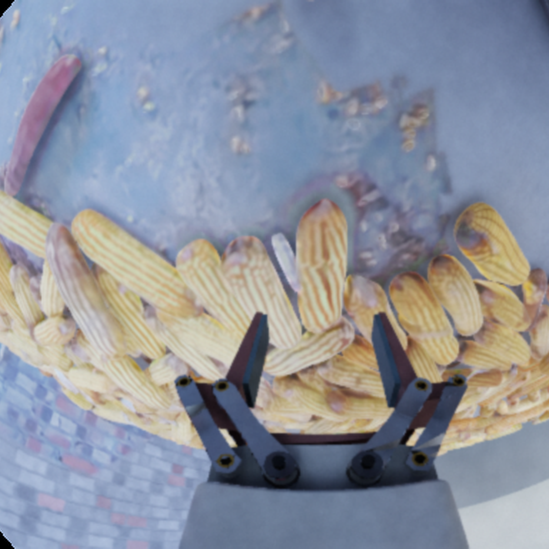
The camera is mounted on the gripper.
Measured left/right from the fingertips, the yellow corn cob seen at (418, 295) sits ten centimetres right.
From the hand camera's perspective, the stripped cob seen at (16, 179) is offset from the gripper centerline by thirteen centimetres up.
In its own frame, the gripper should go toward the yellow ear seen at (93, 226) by twenty-three centimetres left and six centimetres up.
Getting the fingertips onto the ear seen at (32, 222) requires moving thirty-four centimetres left, seven centimetres up and six centimetres forward.
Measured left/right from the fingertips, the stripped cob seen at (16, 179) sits thirty-three centimetres left.
